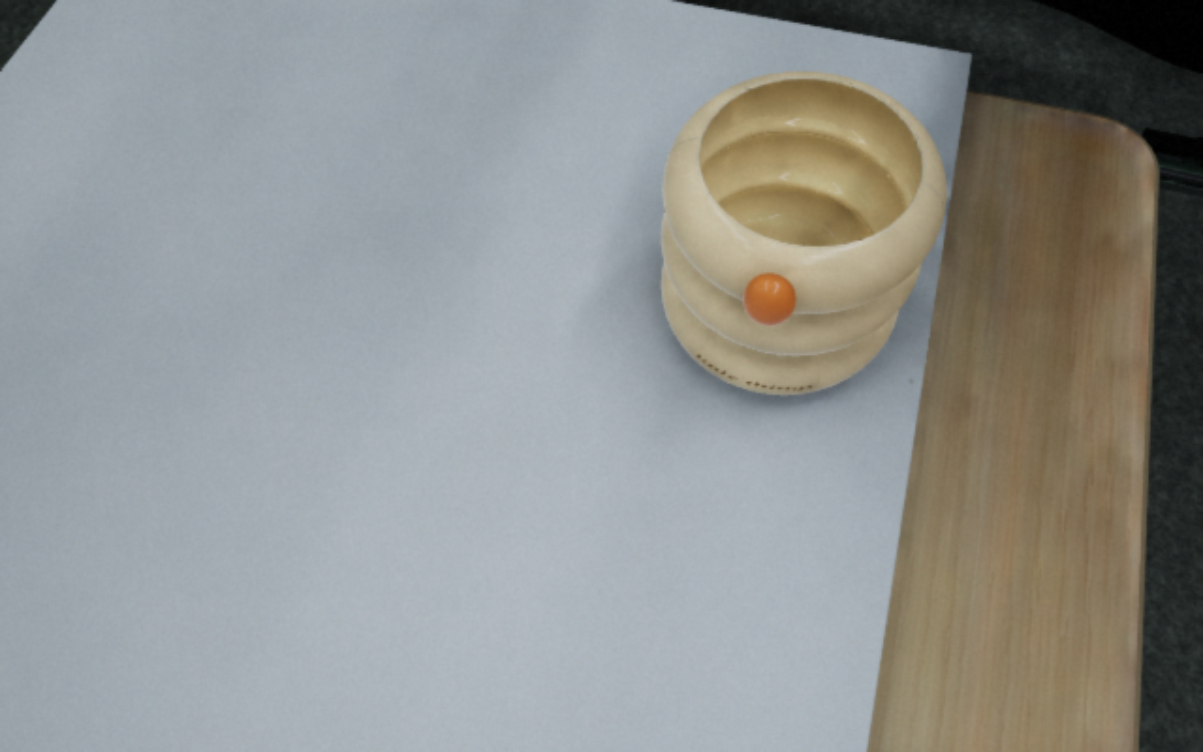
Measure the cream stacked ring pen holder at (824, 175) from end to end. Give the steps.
Actual size ≈ 12.8 cm
Endpoints: (804, 71), (804, 392)
Size in pixels = 392 - 71 = 321 px
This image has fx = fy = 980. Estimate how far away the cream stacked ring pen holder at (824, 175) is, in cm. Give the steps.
Distance from the camera = focal length * actual size / size in pixels = 980 * 12.8 / 321 = 39.1 cm
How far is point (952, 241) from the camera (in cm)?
47.7
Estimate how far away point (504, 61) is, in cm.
51.5
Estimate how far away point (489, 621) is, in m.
0.376
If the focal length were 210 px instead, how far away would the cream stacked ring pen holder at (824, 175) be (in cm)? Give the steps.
Distance from the camera = focal length * actual size / size in pixels = 210 * 12.8 / 321 = 8.4 cm
